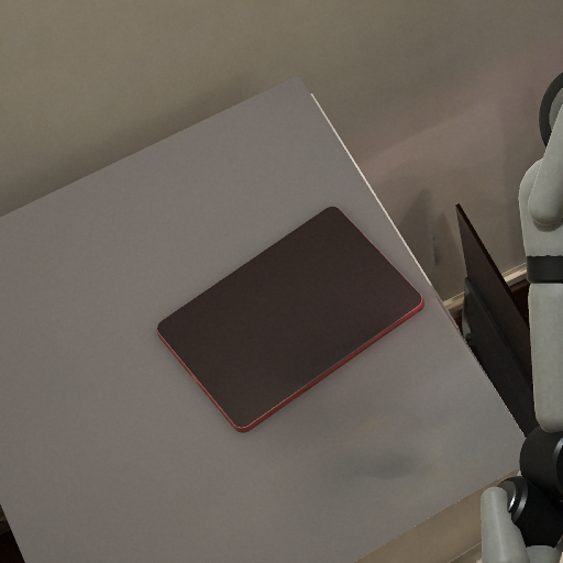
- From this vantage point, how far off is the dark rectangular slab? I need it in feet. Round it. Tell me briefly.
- Looks like 7ft.
